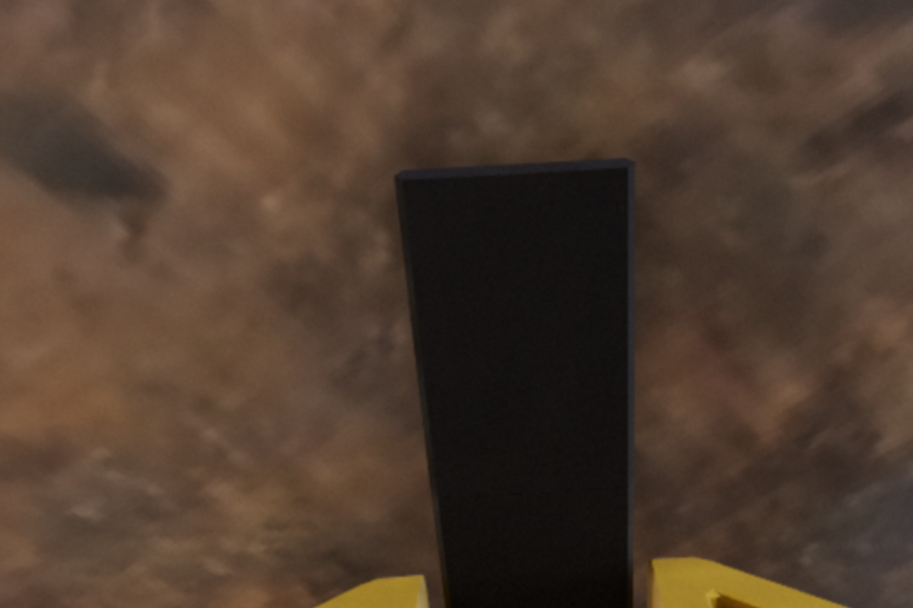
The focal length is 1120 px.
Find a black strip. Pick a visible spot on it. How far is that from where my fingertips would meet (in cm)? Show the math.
Where the fingertips would meet: at (538, 599), depth ≈ 9.8 cm
Black strip: at (506, 483), depth ≈ 8.7 cm
Ahead = object depth - fingertip depth = 8.7 - 9.8 = -1.1 cm
Right of the fingertips ≈ -0.3 cm
Down from the fingertips ≈ -1.2 cm
Total distance = √(ahead² + right² + down²) = √((-1.1)² + (-0.3)² + (-1.2)²) = 1.7 cm
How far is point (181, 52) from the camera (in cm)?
8.8
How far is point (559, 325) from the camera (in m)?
0.080
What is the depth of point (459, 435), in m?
0.085
